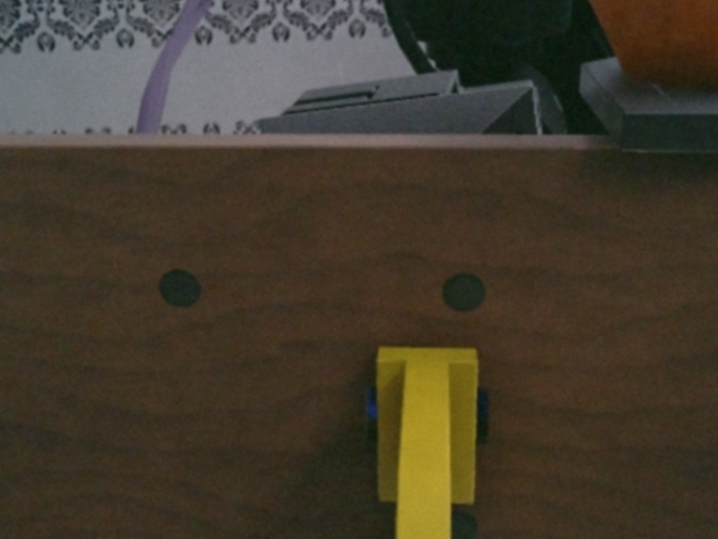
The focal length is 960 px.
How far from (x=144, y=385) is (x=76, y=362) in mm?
11

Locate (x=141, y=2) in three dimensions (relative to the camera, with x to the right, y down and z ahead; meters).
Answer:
(-0.165, -0.203, 0.725)

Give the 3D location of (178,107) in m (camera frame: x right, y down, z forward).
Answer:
(-0.144, -0.129, 0.761)

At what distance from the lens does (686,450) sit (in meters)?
0.140

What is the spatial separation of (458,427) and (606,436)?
0.022m

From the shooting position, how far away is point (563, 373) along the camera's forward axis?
13.7 cm

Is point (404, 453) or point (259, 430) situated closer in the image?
point (404, 453)

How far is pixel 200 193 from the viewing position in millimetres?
130

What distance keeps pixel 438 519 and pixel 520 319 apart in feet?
0.121

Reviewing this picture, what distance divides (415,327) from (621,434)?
0.113 ft

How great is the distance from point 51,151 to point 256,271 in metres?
0.032

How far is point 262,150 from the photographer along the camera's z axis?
4.99 inches

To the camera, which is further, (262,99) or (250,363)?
(262,99)

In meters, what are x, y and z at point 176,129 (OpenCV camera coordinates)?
(-0.146, -0.113, 0.769)

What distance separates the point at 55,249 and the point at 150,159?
0.79 inches

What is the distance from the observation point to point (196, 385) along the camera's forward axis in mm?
142

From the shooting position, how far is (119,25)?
2.397 feet

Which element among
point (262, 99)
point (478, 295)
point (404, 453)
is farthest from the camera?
point (262, 99)

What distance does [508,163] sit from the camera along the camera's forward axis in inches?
4.91

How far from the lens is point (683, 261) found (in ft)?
0.421

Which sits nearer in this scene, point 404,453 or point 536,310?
point 404,453

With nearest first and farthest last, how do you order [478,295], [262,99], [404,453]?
[404,453] < [478,295] < [262,99]

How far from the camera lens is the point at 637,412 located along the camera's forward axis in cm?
13.8
